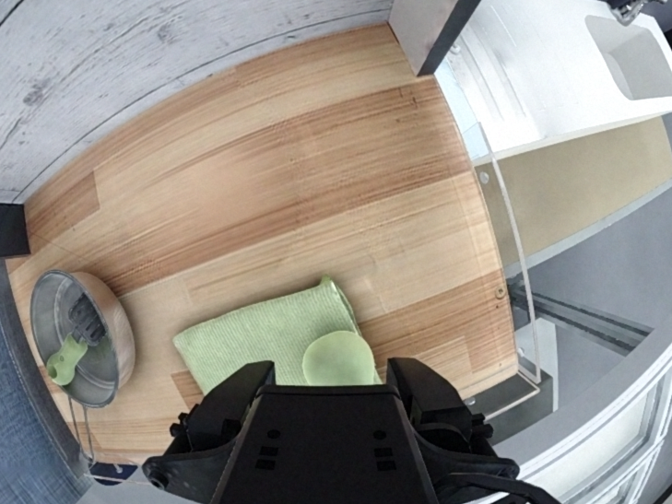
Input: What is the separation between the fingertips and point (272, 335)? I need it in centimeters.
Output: 5.1 cm
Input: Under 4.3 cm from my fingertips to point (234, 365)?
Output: no
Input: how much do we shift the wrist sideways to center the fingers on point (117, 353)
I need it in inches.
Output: left 5.1 in
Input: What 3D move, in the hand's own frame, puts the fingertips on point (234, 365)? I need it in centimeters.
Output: left 5.7 cm / down 1.6 cm / forward 3.9 cm
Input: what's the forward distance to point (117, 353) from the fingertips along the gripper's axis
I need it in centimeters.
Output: 2.1 cm
